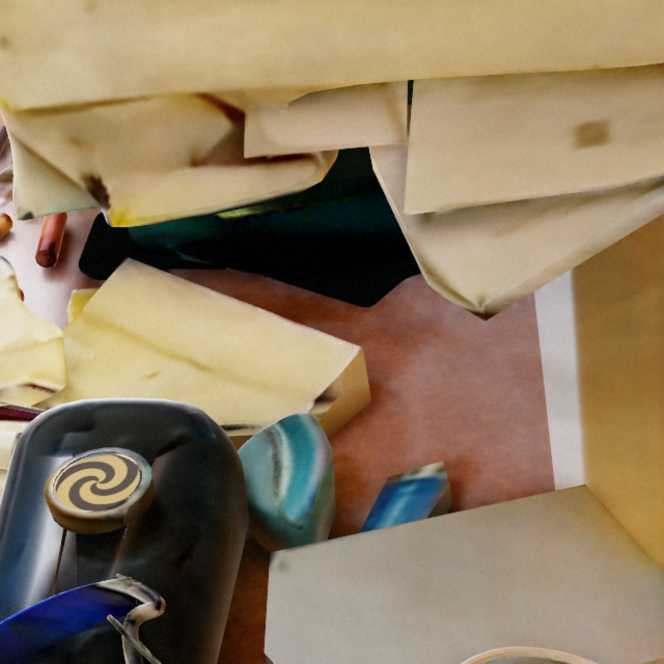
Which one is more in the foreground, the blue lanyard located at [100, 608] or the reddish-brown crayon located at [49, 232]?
blue lanyard
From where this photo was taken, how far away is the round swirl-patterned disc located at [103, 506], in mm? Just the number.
571
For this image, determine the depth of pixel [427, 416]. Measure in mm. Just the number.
688
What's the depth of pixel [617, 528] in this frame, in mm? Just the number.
621
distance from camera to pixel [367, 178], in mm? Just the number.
749
